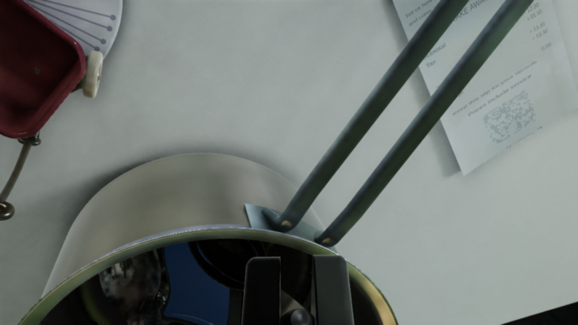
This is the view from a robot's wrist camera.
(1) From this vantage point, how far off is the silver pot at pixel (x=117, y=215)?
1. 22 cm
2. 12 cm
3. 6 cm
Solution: 1
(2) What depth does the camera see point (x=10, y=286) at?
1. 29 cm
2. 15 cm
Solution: 1
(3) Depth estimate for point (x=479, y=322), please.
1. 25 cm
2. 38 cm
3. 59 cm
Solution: 2
